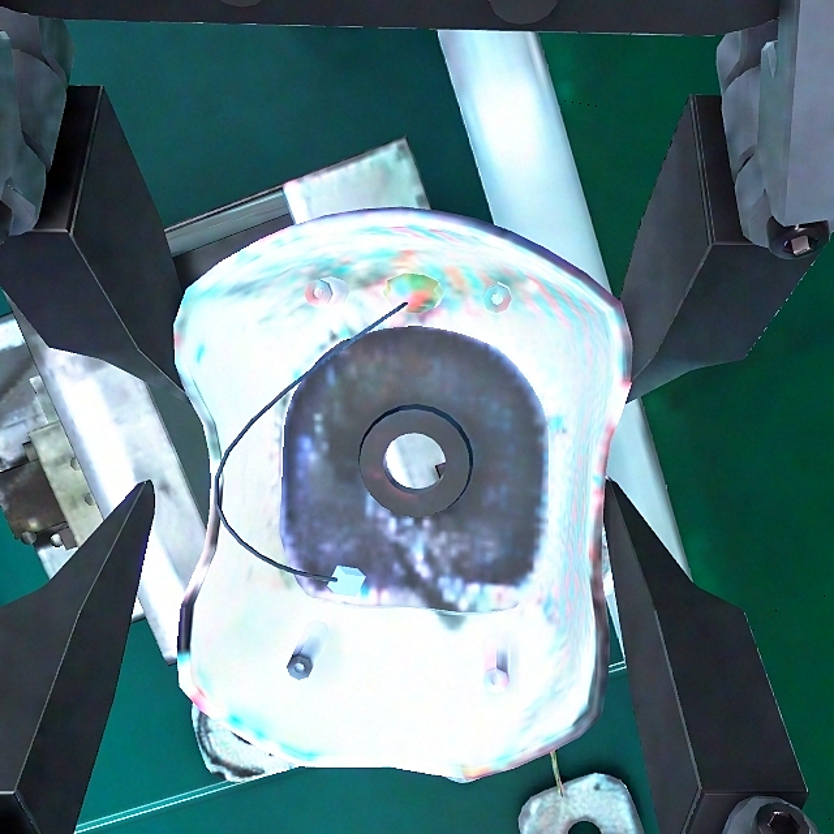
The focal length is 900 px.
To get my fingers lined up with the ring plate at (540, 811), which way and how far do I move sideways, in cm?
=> That's 6.9 centimeters right.
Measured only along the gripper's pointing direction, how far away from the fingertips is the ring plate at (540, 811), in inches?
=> 4.4 inches ahead.
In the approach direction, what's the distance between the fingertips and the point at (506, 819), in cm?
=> Approximately 11.4 centimeters.
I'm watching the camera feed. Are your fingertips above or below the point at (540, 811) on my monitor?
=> The fingertips appear above the point at (540, 811) in the photo.
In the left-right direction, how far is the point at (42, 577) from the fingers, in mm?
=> Should be 177 millimeters left.
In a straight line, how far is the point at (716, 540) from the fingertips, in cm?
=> It measures 32.7 centimeters.
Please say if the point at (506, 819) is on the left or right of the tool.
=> I'm going with right.
